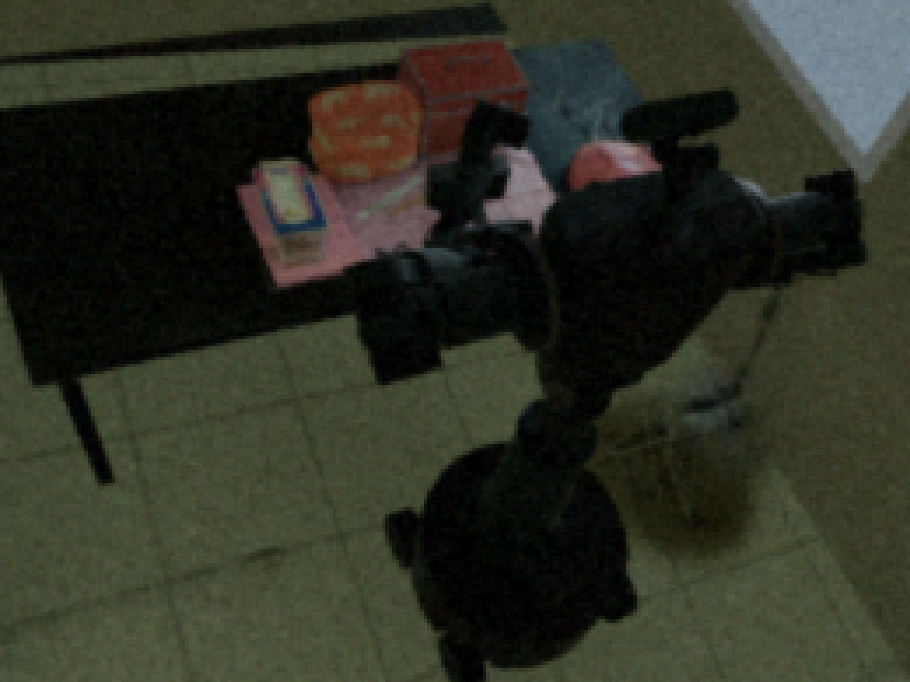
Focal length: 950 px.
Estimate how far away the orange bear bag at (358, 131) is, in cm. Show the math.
True size ≈ 22.6 cm
Edges: (311, 139), (419, 123)
Size in the image = √((419 - 311)² + (139 - 123)²) = 109 px
Distance = focal length × true size / size in the image = 950 × 22.6 / 109 = 197.0 cm
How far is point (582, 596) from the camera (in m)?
2.12
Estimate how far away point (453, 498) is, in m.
2.15
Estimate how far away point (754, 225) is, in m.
1.34
